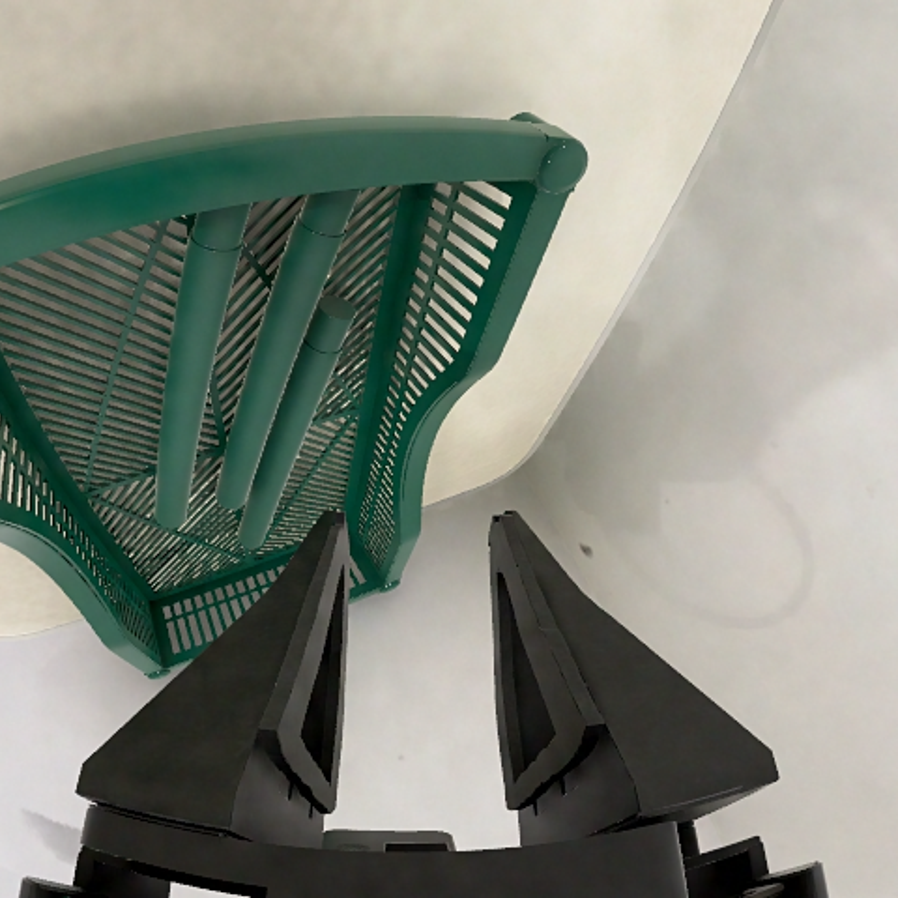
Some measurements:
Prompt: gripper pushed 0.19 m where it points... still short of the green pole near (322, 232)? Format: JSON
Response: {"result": false}

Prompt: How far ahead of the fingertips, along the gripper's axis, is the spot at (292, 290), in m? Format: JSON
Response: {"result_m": 0.110}

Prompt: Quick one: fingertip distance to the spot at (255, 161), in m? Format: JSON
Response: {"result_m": 0.096}

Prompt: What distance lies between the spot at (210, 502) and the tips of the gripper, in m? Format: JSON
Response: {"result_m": 0.246}

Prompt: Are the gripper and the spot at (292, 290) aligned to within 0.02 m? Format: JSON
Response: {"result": false}

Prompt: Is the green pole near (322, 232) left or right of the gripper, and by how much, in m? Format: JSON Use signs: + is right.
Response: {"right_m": -0.034}

